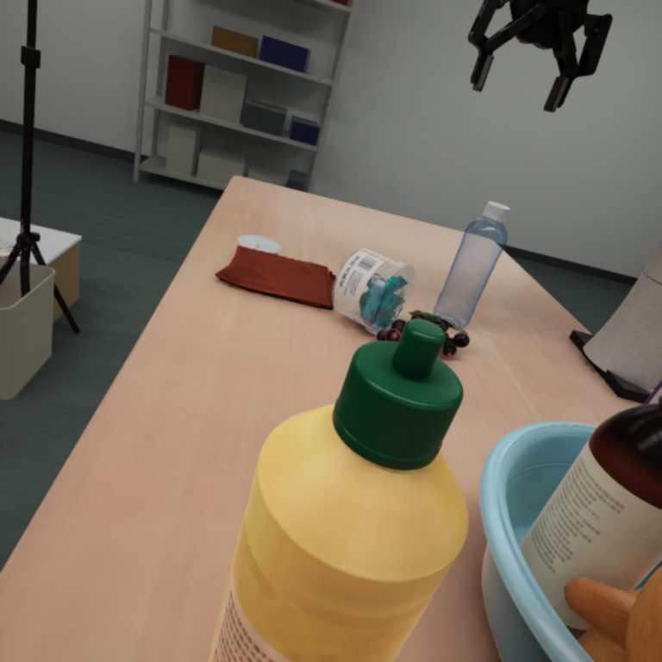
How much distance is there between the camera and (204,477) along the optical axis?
0.36 metres

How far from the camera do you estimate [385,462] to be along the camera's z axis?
11.2 cm

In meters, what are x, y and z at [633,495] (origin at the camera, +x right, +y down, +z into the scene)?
(0.160, 0.087, 0.256)

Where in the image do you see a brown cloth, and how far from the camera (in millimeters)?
(265,276), 689 millimeters

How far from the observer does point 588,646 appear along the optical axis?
26.2 cm

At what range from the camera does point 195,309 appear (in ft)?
1.88

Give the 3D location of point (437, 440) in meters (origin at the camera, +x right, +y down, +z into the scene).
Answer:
(0.025, 0.026, 0.113)

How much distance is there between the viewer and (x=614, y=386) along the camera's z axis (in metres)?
0.68

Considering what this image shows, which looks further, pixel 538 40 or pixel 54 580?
pixel 538 40

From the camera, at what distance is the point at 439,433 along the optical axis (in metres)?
0.11

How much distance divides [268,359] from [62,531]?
262 mm

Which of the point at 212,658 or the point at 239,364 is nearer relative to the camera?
the point at 212,658

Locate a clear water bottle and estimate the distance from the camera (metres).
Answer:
(462, 304), 0.698 metres

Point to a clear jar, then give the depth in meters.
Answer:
(367, 269), 0.598 meters

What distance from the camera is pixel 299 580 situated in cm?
11.4

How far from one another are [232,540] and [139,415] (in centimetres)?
13.9

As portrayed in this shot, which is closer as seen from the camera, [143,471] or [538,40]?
[143,471]

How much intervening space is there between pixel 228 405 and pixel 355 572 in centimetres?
34.6

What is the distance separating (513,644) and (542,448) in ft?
0.46

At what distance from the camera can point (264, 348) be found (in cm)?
53.7
